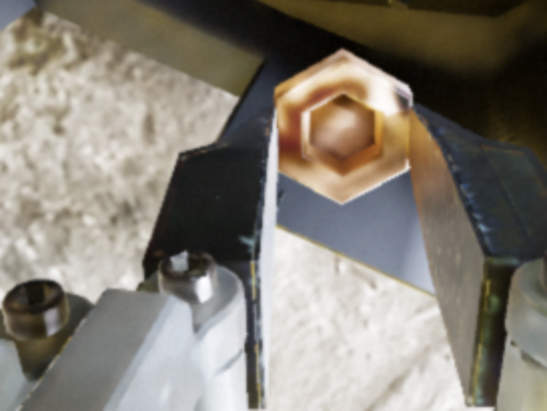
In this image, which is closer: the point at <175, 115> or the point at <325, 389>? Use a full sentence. Between the point at <175, 115> and the point at <325, 389>, the one that comes first in depth is the point at <175, 115>.
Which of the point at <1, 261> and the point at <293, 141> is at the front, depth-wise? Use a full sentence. Between the point at <1, 261> and the point at <293, 141>, the lens is nearest to the point at <293, 141>.
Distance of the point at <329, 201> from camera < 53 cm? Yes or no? Yes.
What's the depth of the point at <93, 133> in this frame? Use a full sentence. The point at <93, 133> has a depth from the camera of 34.8 cm.
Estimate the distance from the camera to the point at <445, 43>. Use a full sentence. Relative to the camera, the point at <445, 43> sits at a depth of 30.1 cm.
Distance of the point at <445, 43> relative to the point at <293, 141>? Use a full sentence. Measured point to point, the point at <293, 141> and the point at <445, 43> are 19.6 cm apart.
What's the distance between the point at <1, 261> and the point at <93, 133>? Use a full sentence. The real-world distance between the point at <1, 261> and the point at <93, 133> is approximately 8.2 cm.
